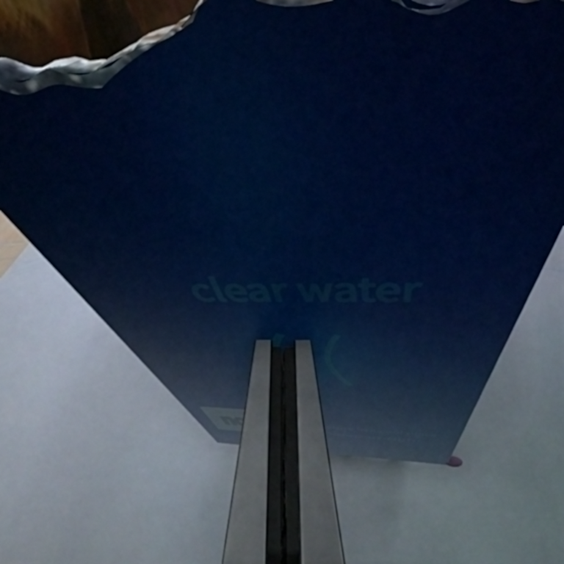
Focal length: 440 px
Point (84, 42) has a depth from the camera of 9.5 centimeters.
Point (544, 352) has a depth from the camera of 22.0 centimeters.
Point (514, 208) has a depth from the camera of 6.4 centimeters.
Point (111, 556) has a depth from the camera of 19.1 centimeters.
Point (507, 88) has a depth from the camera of 5.0 centimeters.
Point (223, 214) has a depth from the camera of 7.0 centimeters.
